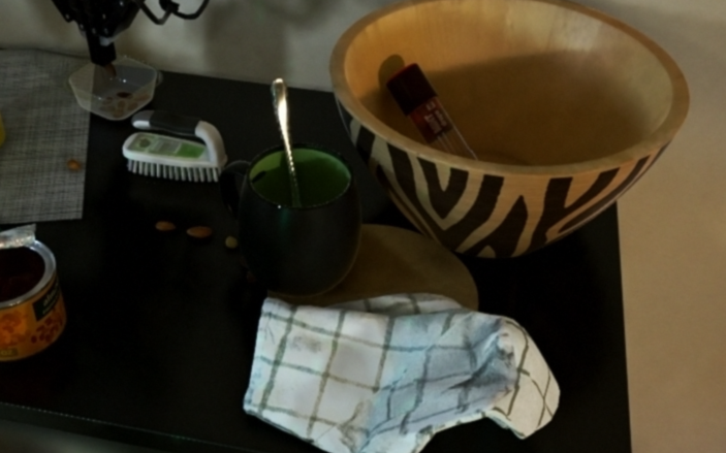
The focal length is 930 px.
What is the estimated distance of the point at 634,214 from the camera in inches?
43.95

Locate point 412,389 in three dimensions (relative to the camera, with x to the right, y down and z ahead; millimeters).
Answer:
(36, 119, 683)

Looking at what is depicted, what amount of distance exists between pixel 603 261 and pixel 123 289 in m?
0.438

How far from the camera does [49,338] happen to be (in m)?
0.754

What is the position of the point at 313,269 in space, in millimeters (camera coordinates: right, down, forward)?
(-40, 35, 754)

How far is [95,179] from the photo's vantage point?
93.3 centimetres

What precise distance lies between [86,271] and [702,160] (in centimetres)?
67.6

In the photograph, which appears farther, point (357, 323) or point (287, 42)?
point (287, 42)

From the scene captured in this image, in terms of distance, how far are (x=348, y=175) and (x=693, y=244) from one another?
21.28 inches

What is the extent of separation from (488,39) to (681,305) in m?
0.461

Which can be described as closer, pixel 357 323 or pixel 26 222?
pixel 357 323

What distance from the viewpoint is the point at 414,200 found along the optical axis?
0.790 metres

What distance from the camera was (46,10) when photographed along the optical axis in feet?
3.583

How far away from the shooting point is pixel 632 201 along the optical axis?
110.6cm

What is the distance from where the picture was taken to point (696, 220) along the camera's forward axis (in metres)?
1.108

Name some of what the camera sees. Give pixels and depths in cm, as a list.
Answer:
- dark mug [306, 236]: 73.4 cm
- white checkered cloth [383, 385]: 71.6 cm
- large wooden bowl [517, 73]: 96.3 cm

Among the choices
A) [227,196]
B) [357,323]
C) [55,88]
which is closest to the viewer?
[357,323]

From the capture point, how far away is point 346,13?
102.3cm
